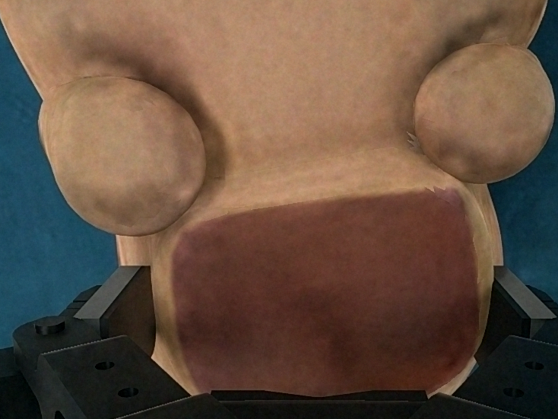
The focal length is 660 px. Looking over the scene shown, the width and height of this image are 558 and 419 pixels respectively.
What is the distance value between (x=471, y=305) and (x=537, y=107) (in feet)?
0.14

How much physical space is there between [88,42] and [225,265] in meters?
0.05

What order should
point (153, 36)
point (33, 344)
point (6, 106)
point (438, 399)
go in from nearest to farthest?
point (438, 399), point (33, 344), point (153, 36), point (6, 106)

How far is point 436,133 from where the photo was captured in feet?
0.43

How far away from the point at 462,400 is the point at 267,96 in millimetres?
80

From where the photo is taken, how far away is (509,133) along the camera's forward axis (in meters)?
0.12

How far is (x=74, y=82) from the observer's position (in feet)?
0.46

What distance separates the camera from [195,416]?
7.0 cm

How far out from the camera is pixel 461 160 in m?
0.13

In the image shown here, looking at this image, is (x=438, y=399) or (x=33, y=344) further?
(x=33, y=344)

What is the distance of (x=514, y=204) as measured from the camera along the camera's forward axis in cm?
24.4

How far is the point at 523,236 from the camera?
246mm

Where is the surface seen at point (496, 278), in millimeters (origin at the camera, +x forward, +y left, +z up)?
(141, -47, -15)

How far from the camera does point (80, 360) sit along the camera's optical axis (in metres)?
0.09

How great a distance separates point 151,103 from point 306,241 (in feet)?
0.13

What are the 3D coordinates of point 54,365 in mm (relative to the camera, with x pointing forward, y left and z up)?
(89, 30, -21)

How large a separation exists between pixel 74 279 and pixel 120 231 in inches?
7.00

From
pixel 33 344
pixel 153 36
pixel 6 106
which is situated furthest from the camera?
pixel 6 106

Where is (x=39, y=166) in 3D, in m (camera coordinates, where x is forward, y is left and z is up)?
(0.288, 0.103, 0.019)

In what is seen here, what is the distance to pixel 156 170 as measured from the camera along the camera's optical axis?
12.3 cm

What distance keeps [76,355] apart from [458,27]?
98mm

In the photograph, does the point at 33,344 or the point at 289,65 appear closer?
the point at 33,344

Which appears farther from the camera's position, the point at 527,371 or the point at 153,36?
the point at 153,36
